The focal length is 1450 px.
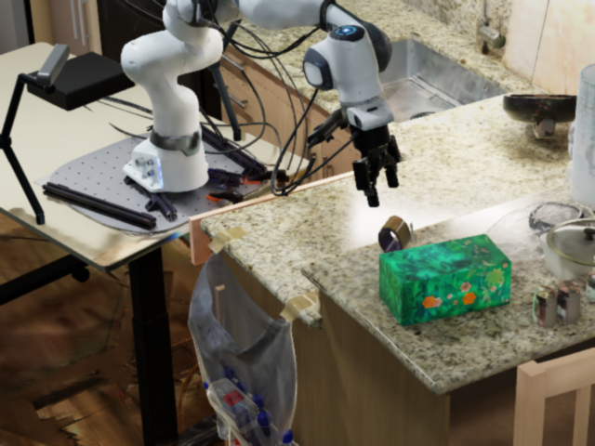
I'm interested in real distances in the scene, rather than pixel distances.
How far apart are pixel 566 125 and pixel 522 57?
0.336 m

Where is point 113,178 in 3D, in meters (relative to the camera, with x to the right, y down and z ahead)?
(-0.461, -0.111, 3.636)

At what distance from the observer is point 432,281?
8.664ft

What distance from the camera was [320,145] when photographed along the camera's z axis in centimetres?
396.4

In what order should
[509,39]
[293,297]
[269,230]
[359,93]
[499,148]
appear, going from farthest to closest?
[509,39], [499,148], [269,230], [293,297], [359,93]

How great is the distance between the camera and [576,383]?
2425mm

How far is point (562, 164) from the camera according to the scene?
3.481 meters

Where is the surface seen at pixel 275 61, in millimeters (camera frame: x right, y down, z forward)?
(-62, -456, 4093)

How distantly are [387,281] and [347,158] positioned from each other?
117.7cm

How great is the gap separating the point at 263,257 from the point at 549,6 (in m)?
1.182

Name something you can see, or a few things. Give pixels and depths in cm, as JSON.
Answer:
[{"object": "green box", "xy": [427, 280], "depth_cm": 263.6}]

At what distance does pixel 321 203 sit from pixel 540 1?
0.942 meters

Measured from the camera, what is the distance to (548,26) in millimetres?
3808

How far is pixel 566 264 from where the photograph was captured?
277.8 cm

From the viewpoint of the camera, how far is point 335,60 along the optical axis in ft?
8.988

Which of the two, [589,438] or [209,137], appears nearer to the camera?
[589,438]

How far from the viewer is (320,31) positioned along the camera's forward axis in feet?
14.074

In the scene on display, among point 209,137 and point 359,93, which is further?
point 209,137
